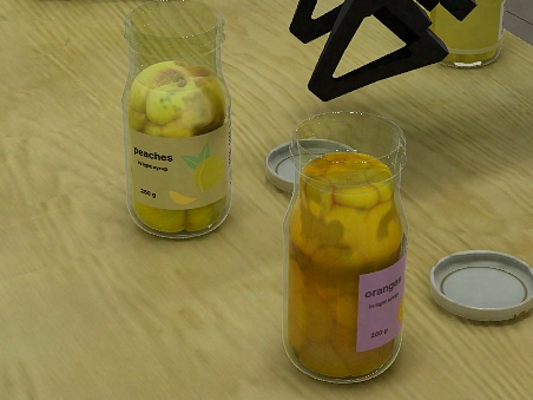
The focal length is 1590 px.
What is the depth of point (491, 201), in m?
0.950
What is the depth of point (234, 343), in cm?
81.8
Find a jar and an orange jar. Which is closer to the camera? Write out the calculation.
Jar: at (178, 66), depth: about 85.2 cm
Orange jar: at (331, 243), depth: about 74.6 cm
Depths: 74.6 < 85.2
Closer to the camera: orange jar
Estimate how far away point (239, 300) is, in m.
0.853
